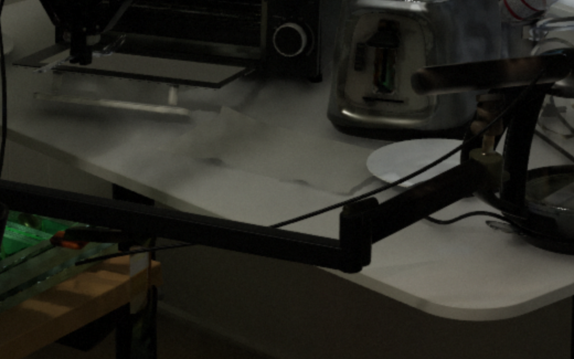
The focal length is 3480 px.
**Question:** Estimate the distance that separates the surface at 35,52 and the surface at 66,211.
(A) 0.83 meters
(B) 1.64 meters
**Answer:** A

**Question:** I'd like the distance from the camera to the surface at 350,276.
(A) 2.20 meters
(B) 3.91 meters
**Answer:** B

**Question:** Determine the distance from the surface at 359,151 to the surface at 350,276.
(A) 0.56 meters
(B) 0.86 meters
(C) 0.37 meters
(D) 0.24 meters
**Answer:** C

**Question:** What is the depth value of the surface at 23,23?
(A) 4.71 meters
(B) 2.81 meters
(C) 1.00 meters
(D) 1.68 meters
**Answer:** A

